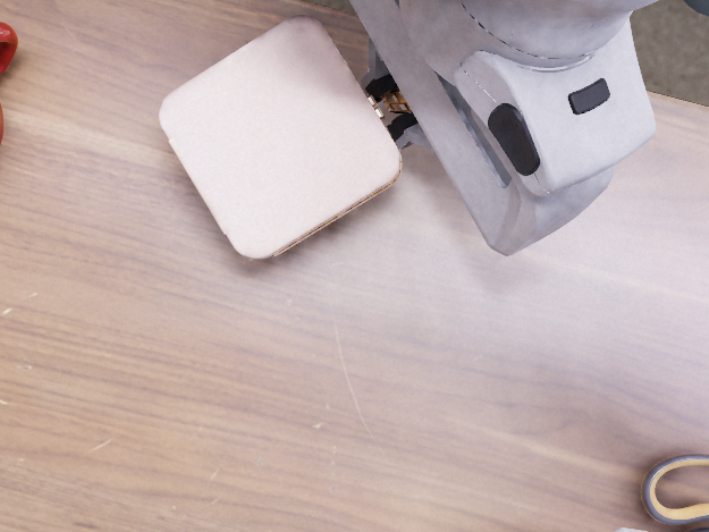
0.4 m — is the spot at (638, 373) closer than that to the camera?
no

Is the separation between the pink jewelry box at (290, 140) and the camera under 0.36 m?
no

how far the spot at (256, 480) from the pink jewelry box at (290, 140)
[metres]
approximately 0.208 m

Give the depth of the spot at (244, 204) relative to the camera. [metres]
approximately 0.581 m

I need to know if the spot at (681, 49) is closer than 1.1 m to the camera.
no

